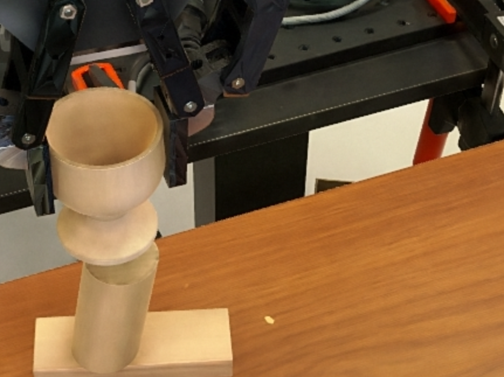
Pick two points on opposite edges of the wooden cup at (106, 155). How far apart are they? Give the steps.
Physical span ≈ 7.0 cm
Opposite edges: (101, 87), (114, 264)
Apparent span = √((114 − 101)² + (264 − 87)²) = 177 px
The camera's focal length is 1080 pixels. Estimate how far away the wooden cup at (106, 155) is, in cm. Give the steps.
Depth = focal length × physical span ÷ apparent span = 1080 × 7.0 ÷ 177 = 42.7 cm
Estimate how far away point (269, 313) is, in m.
0.56
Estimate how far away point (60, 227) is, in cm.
43.9
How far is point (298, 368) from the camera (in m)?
0.53
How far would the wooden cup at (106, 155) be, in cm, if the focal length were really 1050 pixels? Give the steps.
Depth = focal length × physical span ÷ apparent span = 1050 × 7.0 ÷ 177 = 41.5 cm
